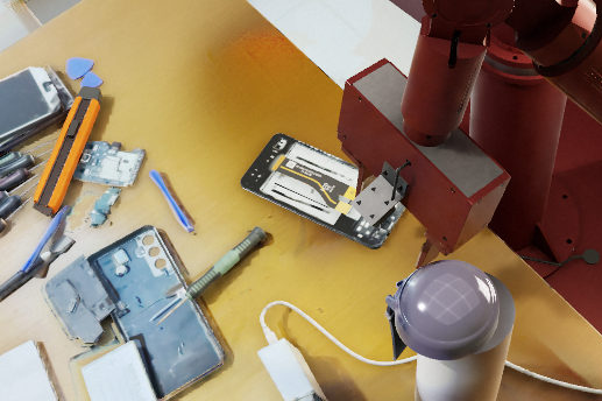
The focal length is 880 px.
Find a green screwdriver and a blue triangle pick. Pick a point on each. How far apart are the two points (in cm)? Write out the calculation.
Green screwdriver: pixel (222, 264), depth ~ 83.0 cm
Blue triangle pick: pixel (72, 69), depth ~ 99.4 cm
Gap across the image ~ 28.6 cm
Depth gap = 99.4 - 83.0 = 16.4 cm
Distance = sqrt(gap across the image**2 + depth gap**2) = sqrt(28.6**2 + 16.4**2) = 33.0 cm
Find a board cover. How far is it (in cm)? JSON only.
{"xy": [99, 297], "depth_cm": 82.6}
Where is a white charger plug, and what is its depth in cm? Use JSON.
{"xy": [278, 354], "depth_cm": 74.4}
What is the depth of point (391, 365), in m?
0.780
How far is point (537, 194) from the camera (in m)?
1.327
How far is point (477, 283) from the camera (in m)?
0.569
